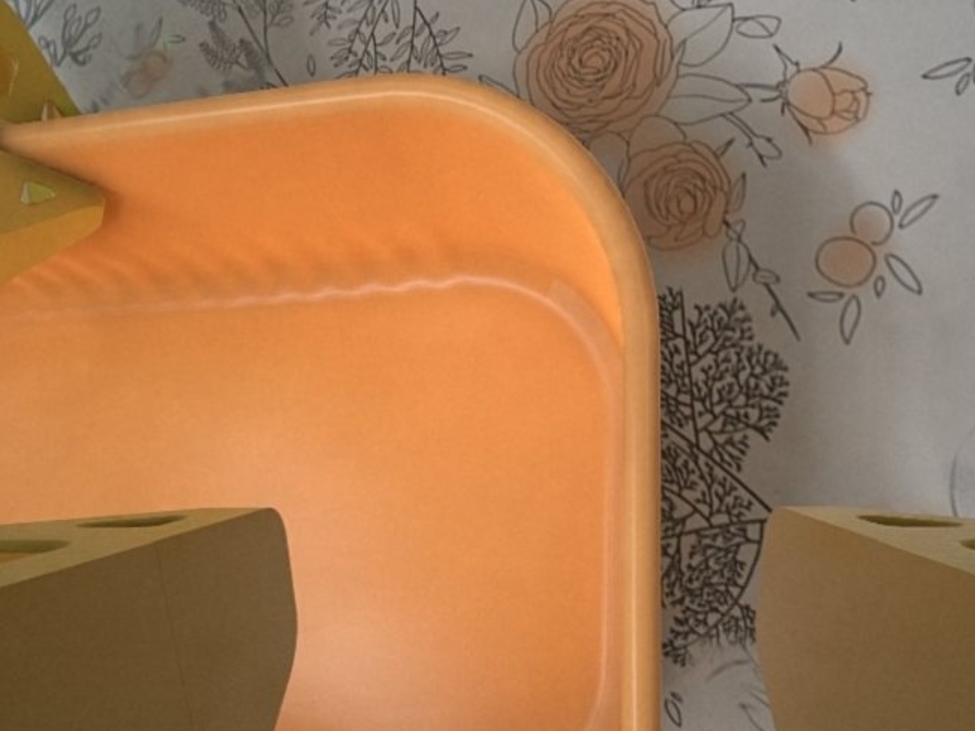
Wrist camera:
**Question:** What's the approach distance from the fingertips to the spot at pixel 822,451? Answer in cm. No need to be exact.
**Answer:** I'd say 10 centimetres.

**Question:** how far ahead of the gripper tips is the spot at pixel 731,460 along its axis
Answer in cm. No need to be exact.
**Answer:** Close to 11 centimetres.

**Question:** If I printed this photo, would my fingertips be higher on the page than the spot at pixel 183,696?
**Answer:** Yes.

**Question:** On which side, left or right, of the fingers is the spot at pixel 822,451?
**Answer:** Right.

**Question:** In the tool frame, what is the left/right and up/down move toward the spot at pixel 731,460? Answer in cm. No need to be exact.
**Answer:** The gripper should go 4 centimetres to the right and 4 centimetres down.

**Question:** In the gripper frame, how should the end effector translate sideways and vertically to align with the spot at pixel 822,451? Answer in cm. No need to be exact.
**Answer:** The sideways and vertical offset from the gripper's axis to the spot at pixel 822,451 is 6 centimetres to the right and 3 centimetres down.

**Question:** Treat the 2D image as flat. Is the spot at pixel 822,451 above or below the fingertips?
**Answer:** The spot at pixel 822,451 appears above the fingertips in the 2D image.

